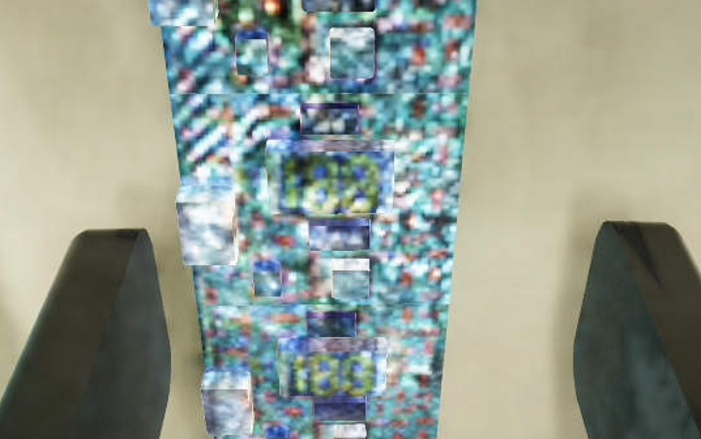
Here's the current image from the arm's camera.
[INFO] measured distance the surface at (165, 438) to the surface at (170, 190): 4 centimetres
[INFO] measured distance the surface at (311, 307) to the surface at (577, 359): 3 centimetres
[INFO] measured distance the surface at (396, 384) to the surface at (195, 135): 4 centimetres
